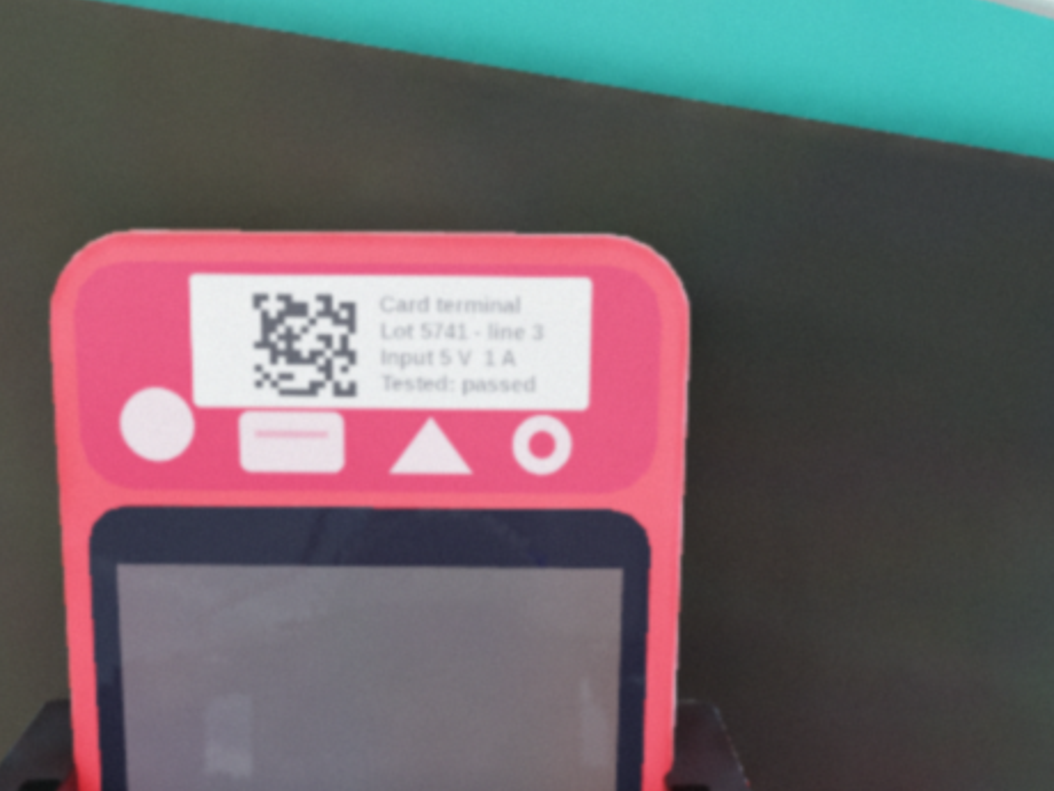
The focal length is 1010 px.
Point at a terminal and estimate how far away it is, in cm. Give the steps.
Position in the image: (333, 539)
Edge pixels: (67, 613), (677, 613)
Apparent span = 677 - 67 = 610 px
Actual span ~ 6.1 cm
Distance = focal length * actual span / apparent span = 1010 * 6.1 / 610 = 10.1 cm
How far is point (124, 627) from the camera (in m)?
0.10
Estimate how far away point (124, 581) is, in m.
0.10
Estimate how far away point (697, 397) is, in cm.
15.5
